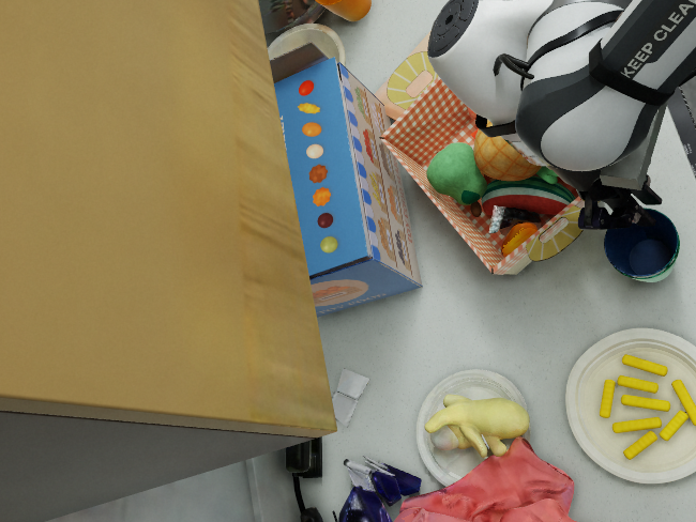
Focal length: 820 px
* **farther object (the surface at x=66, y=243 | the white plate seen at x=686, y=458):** white plate seen at x=686, y=458
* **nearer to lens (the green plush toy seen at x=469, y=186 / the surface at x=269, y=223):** surface at x=269, y=223
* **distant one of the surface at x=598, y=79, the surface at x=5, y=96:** surface at x=598, y=79
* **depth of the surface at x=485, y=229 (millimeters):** 1088
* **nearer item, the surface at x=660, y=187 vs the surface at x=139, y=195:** surface at x=139, y=195
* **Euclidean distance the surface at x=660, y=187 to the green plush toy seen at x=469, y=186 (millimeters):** 232
